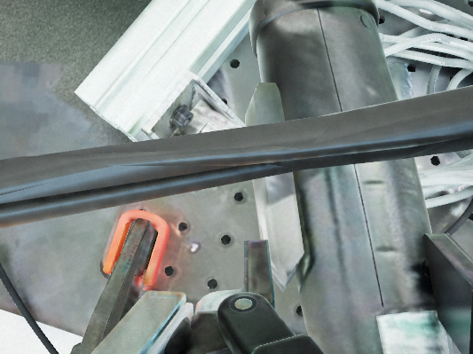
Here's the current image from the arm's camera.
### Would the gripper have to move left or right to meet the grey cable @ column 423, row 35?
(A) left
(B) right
B

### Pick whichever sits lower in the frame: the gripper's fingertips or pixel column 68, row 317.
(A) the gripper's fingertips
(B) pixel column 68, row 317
B

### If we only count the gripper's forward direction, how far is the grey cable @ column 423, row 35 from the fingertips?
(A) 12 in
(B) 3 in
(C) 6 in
C

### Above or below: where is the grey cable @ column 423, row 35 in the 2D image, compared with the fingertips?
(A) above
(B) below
A

